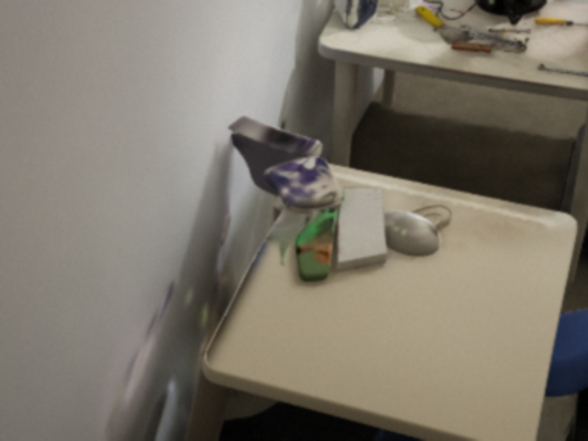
Question: 400 cm: is the light grey box at (359, 239) farther than that from the camera?
Answer: No.

Question: how far is it the shiny silver dome at (401, 225) to the surface at (267, 435)
In centimetres, please. Leave out the unit.
Answer: 67

Question: Who's closer to the camera, the yellow putty knife at (447, 34) or the shiny silver dome at (401, 225)?
Answer: shiny silver dome

Question: Estimate the camera's range to the red screwdriver at (470, 45). In centimetres, please. Leave out the unit.
Answer: 266

Question: What's the distance to the long silver wrench at (552, 68) from the camera position? In centimetres, please. Leave out the unit.
Answer: 260

Question: Roughly how far is the long silver wrench at (552, 68) from the surface at (417, 11) in the actual scene? In centimetres, please. Leave out the unit.
Answer: 42

Question: What distance is the surface at (406, 225) from the camera at? In centimetres, please. Leave out the unit.
Answer: 215

Question: Estimate how far the surface at (406, 225) lies from the red screwdriver at (470, 45) in the physical scene. In centimetres, please. Leave out the unit.
Answer: 72

